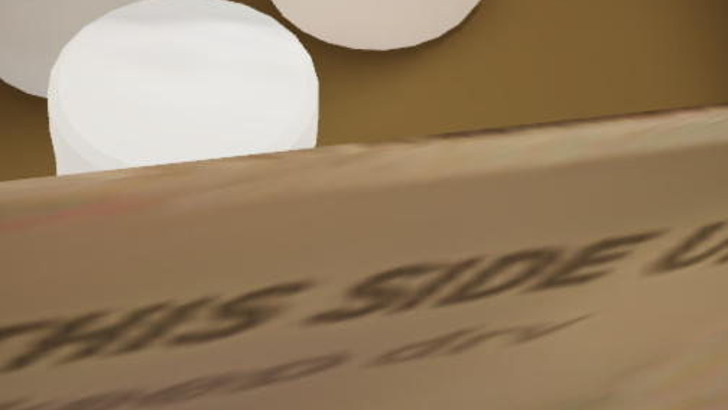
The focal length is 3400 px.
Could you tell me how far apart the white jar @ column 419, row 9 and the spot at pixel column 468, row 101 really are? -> 3 centimeters.
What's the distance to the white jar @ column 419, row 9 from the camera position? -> 102 centimeters.
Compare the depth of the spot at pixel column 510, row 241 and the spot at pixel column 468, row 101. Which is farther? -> The spot at pixel column 468, row 101.
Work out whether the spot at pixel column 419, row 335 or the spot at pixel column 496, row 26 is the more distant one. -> The spot at pixel column 496, row 26.
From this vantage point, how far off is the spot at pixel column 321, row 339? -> 88 centimeters.
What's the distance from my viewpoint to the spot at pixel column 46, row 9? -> 98 centimeters.
